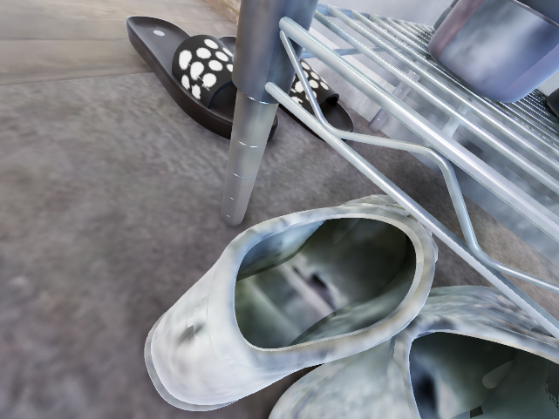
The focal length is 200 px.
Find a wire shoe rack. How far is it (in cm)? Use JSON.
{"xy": [272, 54], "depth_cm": 7.9}
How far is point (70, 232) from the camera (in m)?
0.149
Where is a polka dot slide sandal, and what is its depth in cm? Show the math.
Pixel: (210, 66)
Edges: (165, 88), (222, 43)
Apparent size = sqrt((222 - 165)**2 + (88 - 43)**2) = 73 px
Real size ~ 9.3 cm
Distance = focal length * real size / apparent size = 200 * 9.3 / 73 = 25.5 cm
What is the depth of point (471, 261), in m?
0.070
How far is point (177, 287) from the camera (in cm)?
15.2
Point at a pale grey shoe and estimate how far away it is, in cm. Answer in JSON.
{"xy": [352, 286], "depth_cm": 16.7}
